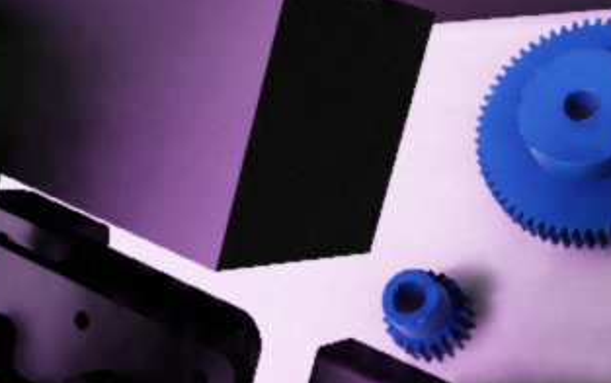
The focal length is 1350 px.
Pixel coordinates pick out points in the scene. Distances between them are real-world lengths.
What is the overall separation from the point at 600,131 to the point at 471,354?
2.56 inches

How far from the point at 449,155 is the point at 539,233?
0.039 meters

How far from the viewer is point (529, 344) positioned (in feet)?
1.092

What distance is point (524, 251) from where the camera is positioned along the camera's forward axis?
344mm

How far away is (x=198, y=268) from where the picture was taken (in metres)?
0.383

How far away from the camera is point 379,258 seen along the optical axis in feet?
1.182

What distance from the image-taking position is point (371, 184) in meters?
0.132

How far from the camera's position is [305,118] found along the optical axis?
0.391ft

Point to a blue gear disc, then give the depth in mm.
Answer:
(602, 170), 328 mm

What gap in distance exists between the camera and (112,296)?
17.5 cm

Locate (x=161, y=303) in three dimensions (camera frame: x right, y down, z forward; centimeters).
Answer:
(-1.9, 1.5, 18.0)

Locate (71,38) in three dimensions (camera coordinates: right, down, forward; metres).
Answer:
(-0.021, -0.014, 0.124)

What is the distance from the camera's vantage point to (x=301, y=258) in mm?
126

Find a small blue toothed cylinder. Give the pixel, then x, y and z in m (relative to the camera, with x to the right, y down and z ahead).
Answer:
(436, 329), at (0.032, 0.034, 0.331)
